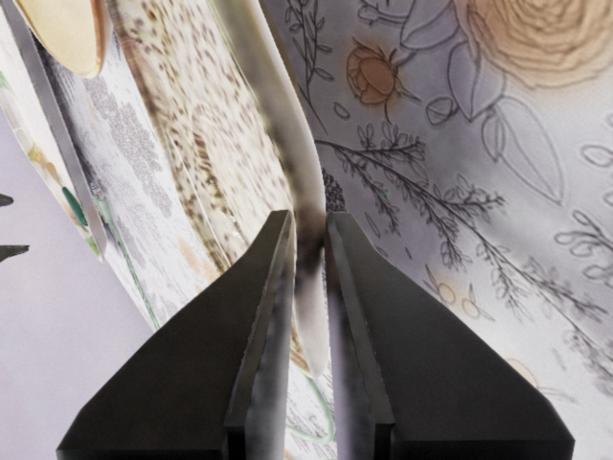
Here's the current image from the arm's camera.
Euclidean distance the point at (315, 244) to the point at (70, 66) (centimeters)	23.1
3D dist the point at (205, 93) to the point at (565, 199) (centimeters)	10.5
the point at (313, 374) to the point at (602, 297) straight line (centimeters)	8.3
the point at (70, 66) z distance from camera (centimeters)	29.9
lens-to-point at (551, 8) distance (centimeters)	10.4
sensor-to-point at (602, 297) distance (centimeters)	12.5
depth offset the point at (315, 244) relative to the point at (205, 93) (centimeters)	-4.7
